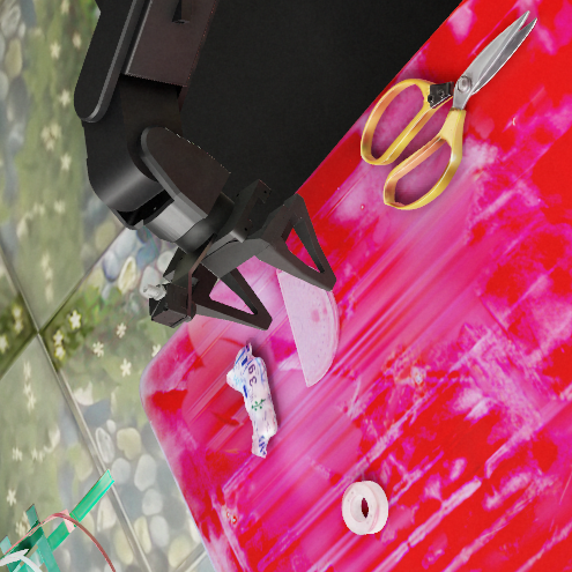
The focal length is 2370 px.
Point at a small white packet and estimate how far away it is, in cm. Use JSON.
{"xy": [245, 364], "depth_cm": 203.2}
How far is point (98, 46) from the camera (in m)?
1.905
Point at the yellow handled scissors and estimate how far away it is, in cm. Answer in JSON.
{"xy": [489, 62], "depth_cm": 182.8}
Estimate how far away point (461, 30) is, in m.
1.862
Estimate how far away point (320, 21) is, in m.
2.352
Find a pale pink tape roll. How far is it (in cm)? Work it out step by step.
Pixel: (372, 518)
Edge pixels: (365, 481), (365, 533)
Apparent span = 533 - 481 = 52 px
Real span ≈ 4.2 cm
Distance = focal length · real span / apparent span = 2370 · 4.2 / 52 = 191.4 cm
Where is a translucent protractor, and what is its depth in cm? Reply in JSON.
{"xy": [317, 351], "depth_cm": 198.0}
